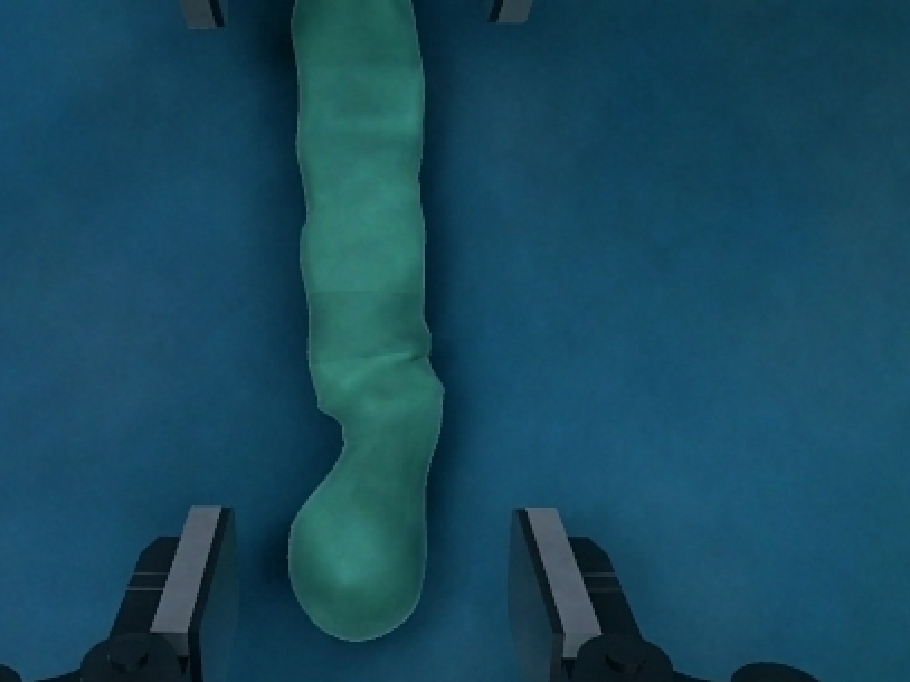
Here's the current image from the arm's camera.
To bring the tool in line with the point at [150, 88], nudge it left.
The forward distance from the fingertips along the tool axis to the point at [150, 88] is 6.2cm.
